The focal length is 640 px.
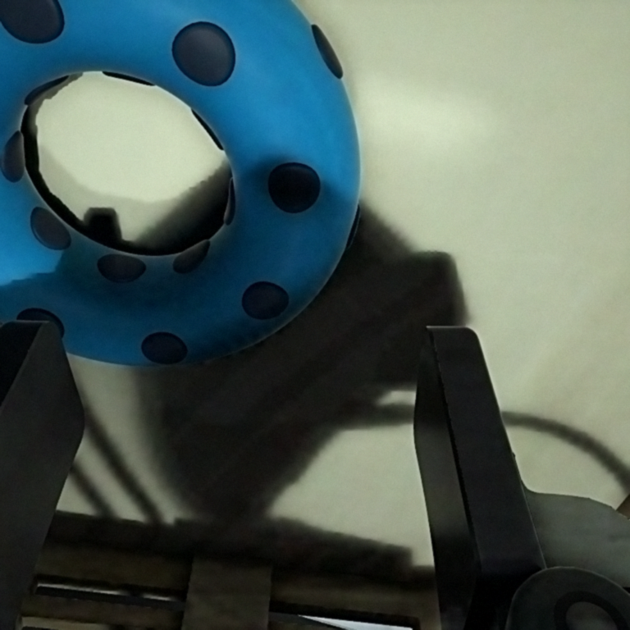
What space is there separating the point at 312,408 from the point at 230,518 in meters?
0.065

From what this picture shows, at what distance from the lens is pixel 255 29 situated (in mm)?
104

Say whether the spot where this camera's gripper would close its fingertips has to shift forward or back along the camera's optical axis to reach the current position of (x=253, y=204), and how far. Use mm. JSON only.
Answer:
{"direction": "forward", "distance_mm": 27}

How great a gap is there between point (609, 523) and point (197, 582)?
20.1cm

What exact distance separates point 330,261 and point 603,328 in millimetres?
87

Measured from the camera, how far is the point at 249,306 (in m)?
0.134

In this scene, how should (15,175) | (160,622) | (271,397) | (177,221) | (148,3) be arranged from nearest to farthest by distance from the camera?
(148,3), (15,175), (177,221), (271,397), (160,622)

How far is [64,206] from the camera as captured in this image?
15.3cm

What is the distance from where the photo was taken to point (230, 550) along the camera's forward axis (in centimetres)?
24.6

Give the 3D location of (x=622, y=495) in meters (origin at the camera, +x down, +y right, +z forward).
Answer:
(0.062, 0.106, 0.221)

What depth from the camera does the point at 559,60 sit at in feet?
0.427

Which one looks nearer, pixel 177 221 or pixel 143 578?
pixel 177 221

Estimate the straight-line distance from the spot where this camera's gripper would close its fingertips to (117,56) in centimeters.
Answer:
5.6

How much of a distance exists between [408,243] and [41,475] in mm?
103

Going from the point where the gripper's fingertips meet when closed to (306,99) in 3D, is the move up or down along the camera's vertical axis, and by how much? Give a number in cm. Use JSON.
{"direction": "up", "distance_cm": 4.6}

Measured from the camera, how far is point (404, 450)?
0.207 metres

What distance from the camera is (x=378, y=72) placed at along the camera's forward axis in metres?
0.132

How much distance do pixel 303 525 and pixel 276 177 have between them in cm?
15.7

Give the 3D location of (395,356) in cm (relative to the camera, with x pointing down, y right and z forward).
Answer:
(1.2, 2.3, 18.2)

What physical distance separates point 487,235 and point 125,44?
94 mm

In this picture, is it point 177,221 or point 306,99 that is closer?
point 306,99

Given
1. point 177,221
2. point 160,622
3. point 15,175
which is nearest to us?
point 15,175

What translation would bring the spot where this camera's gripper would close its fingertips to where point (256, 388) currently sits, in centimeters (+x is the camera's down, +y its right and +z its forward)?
(1.4, -0.6, 9.3)

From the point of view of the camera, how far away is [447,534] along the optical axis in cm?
7.2

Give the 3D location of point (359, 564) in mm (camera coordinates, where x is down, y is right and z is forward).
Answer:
(98, 18, 251)

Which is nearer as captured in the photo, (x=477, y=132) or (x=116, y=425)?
(x=477, y=132)

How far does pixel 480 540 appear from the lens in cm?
6.0
